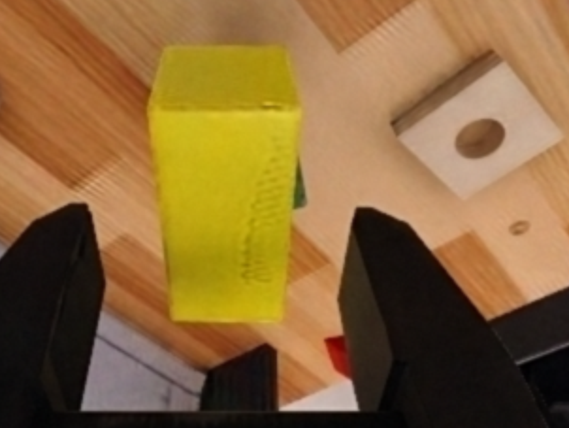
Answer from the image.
Q1. Roughly how long would you say the yellow block at (251, 134) is? I need it in cm.
A1. 6.5 cm

Q2. How wide is the yellow block at (251, 134), so I know how far to open the claw? I need it in cm.
A2. 2.7 cm

Q3. what's the real distance the square wooden block at (507, 131) to the yellow block at (251, 134)
I need it in cm.
A3. 12.8 cm

Q4. Along the viewing direction, how far away is the yellow block at (251, 134)? I need it in cm.
A4. 9.1 cm

